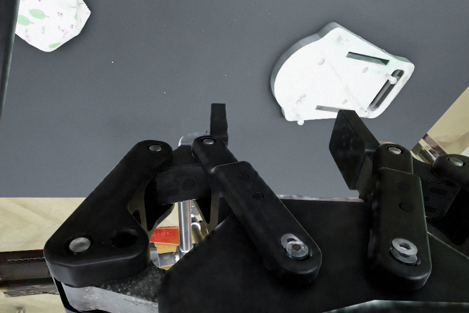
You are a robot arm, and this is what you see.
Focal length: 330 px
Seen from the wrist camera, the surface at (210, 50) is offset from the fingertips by 0.045 meters to the left.
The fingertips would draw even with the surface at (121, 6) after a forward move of 0.375 meters.
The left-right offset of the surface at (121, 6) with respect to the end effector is 0.171 meters to the left.
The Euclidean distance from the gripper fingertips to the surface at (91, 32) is 0.433 meters.
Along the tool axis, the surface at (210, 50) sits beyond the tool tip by 0.423 meters.
